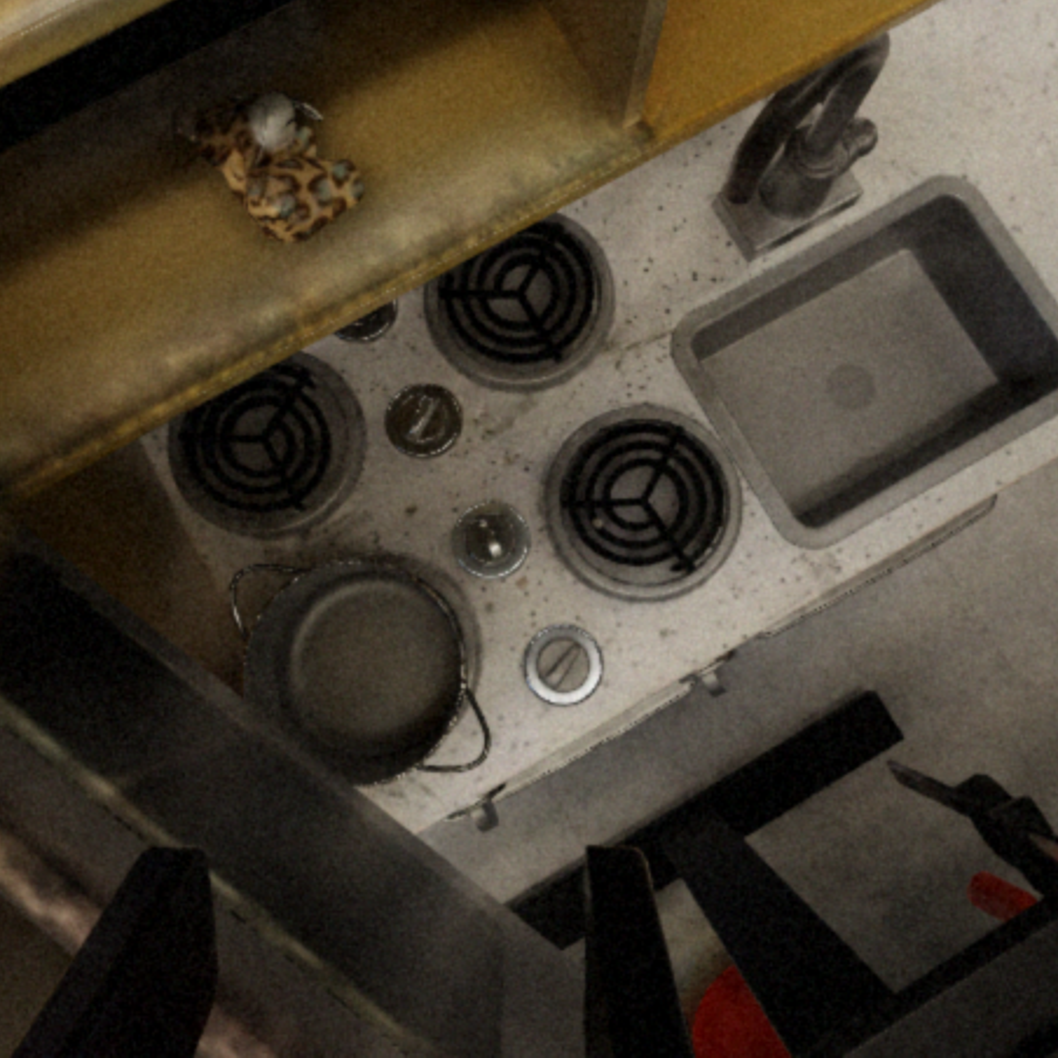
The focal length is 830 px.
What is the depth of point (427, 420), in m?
0.56
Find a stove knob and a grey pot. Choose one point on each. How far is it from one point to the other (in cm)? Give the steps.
Stove knob: pixel (572, 661), depth ≈ 52.9 cm
Grey pot: pixel (321, 661), depth ≈ 53.1 cm
Difference across the image ≈ 16.1 cm
Depth difference = 53.1 - 52.9 = 0.2 cm
Straight-line distance = √(difference across the image² + depth difference²) = √(16.1² + 0.2²) = 16.1 cm
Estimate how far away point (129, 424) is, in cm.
32.5
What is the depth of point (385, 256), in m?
0.33
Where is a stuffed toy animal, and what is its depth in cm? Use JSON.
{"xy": [300, 190], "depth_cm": 30.8}
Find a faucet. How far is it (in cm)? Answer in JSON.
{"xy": [787, 101], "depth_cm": 40.3}
